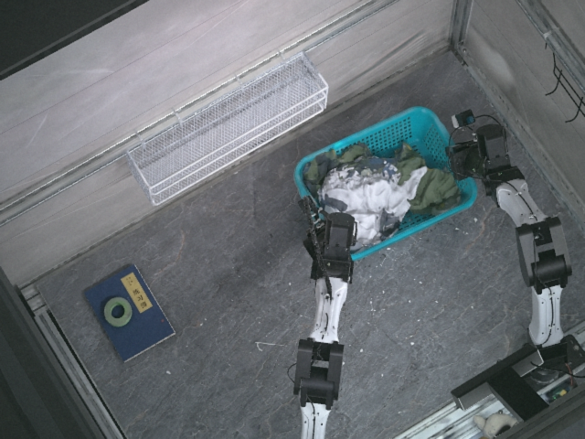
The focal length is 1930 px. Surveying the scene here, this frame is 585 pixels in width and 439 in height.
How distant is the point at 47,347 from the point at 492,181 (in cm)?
114.3

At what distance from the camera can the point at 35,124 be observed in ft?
12.036

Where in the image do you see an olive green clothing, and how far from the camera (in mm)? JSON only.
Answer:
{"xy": [409, 161], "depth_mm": 4331}

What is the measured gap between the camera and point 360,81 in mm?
4452

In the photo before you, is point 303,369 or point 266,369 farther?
point 266,369

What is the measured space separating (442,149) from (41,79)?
3.712ft

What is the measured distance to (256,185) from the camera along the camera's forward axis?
14.343 feet

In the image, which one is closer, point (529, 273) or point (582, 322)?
point (529, 273)

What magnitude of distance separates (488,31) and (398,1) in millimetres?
287

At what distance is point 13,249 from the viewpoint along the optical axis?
414.9 centimetres

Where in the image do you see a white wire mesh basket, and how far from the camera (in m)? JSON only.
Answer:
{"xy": [133, 169], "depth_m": 3.995}

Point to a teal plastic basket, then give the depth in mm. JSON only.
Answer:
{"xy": [429, 118], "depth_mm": 4327}

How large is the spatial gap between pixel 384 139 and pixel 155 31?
88.4 centimetres

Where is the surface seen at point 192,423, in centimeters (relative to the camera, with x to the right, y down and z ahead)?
(-21.7, 44.2, 417.4)

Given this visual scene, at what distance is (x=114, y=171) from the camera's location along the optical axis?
409.7 centimetres

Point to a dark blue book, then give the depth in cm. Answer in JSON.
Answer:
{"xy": [124, 337], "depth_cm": 423.2}

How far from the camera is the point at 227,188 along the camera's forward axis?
4369 millimetres

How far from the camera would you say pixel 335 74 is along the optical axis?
4335 mm

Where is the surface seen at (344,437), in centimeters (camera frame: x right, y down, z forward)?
(11.2, 47.1, 416.1)

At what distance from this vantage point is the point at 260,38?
3.933 meters

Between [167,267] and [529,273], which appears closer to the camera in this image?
[529,273]
